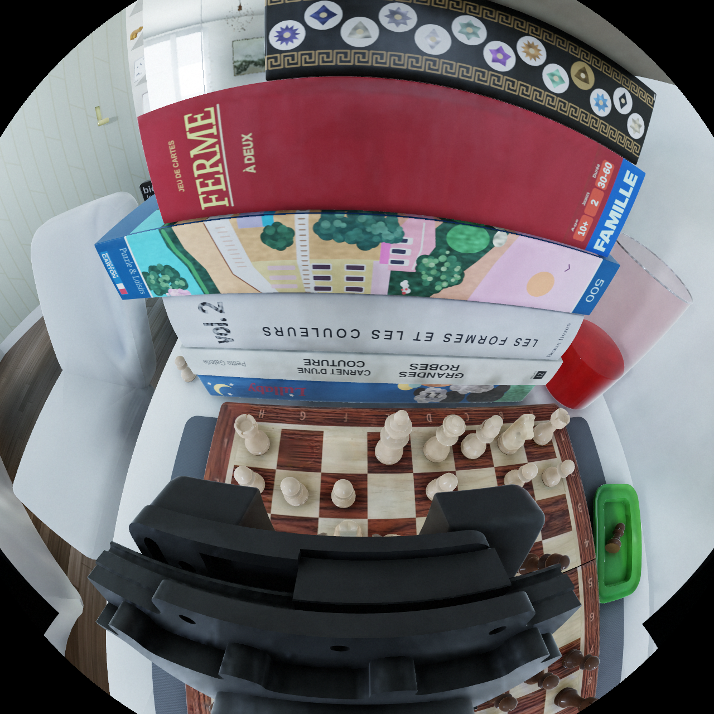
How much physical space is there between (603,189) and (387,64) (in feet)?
0.408

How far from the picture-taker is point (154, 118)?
7.6 centimetres

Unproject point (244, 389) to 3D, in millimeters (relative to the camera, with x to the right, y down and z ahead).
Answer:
(-95, 27, 230)

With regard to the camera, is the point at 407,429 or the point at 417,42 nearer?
the point at 417,42

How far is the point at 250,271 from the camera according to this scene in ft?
0.480

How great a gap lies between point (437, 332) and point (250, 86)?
168mm

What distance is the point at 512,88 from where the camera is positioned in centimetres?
7.2

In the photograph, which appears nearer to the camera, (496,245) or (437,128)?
(437,128)

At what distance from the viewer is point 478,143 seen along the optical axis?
93 millimetres

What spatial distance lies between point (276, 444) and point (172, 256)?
0.138m

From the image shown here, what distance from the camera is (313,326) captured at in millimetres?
176

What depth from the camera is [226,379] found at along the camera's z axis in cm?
21.9

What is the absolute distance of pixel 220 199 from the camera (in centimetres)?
11.6

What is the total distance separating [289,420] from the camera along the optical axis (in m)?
0.199

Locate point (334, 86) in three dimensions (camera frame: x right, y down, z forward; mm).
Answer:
(-9, -106, 78)

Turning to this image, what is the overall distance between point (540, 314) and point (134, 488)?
34.3 cm

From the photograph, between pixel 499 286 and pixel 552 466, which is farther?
pixel 552 466
